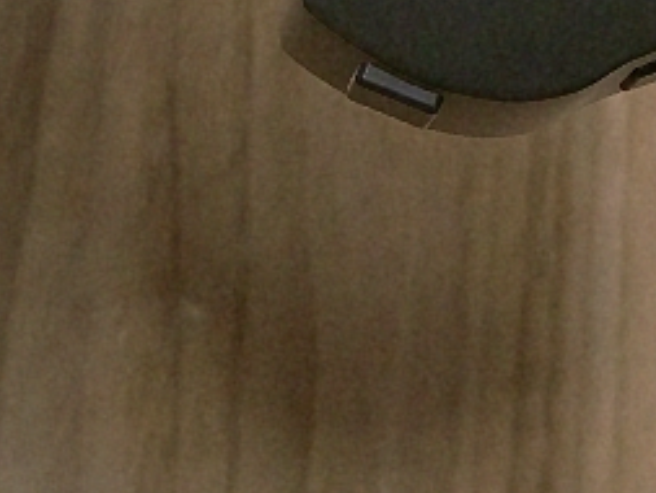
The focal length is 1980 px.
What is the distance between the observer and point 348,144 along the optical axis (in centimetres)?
26.7

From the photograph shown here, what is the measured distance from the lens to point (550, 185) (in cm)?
27.4

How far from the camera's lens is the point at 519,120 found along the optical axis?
0.17 m

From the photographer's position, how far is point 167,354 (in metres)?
0.25

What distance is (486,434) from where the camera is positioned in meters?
0.26

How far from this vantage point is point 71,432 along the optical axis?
0.24 meters

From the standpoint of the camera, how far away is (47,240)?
0.821 feet

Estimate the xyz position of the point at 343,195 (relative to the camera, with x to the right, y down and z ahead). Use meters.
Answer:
(0.002, -0.007, 0.264)

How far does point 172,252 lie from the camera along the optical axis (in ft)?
0.83

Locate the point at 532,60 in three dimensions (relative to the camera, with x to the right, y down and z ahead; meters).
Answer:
(0.017, -0.015, 0.164)

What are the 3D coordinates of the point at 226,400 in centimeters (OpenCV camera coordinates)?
(-1.3, 1.9, 25.0)

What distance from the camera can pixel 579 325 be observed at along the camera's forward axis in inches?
10.54
